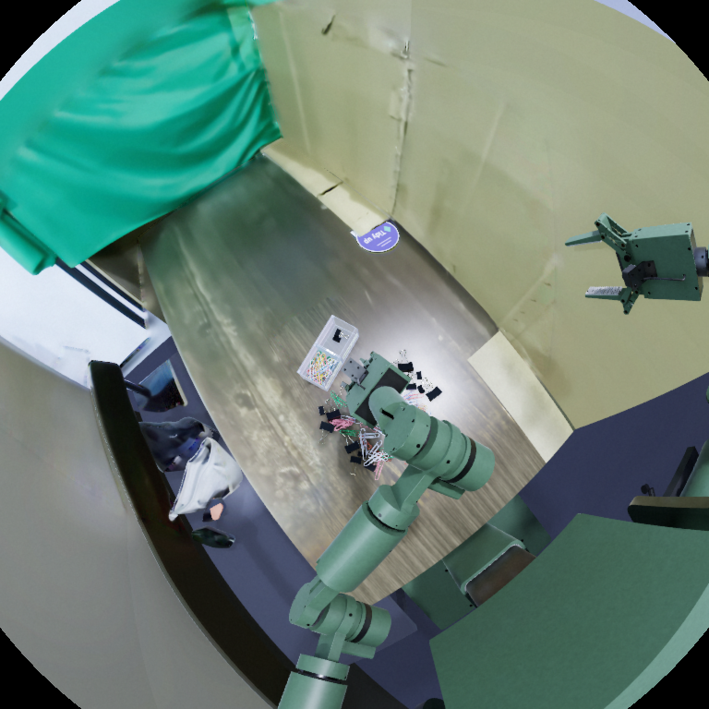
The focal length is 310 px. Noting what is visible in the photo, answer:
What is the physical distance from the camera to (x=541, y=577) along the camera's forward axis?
0.915 ft

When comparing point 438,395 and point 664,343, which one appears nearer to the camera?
point 664,343

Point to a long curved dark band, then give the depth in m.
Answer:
(184, 572), 0.627 m

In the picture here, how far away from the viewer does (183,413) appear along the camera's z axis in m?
1.062

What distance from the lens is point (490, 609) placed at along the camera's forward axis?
290mm

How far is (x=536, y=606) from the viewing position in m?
0.232

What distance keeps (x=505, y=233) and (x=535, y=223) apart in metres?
0.088

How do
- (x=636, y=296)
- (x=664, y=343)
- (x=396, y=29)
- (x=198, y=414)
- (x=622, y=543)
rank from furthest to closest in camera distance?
(x=198, y=414) → (x=396, y=29) → (x=664, y=343) → (x=636, y=296) → (x=622, y=543)

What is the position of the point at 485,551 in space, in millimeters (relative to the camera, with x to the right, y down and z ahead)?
(259, 391, 487)

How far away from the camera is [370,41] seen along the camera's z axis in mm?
445

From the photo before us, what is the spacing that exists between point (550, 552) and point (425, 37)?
91.1 centimetres

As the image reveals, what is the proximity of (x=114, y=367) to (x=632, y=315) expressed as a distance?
1505 millimetres

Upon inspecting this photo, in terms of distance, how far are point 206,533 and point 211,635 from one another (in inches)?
13.29

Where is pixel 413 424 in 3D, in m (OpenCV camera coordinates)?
(0.054, 0.065, 0.278)

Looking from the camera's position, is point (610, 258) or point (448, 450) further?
point (610, 258)

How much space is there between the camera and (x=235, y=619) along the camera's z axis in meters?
0.618

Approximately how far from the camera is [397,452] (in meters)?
0.279

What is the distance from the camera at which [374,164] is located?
79.7 centimetres
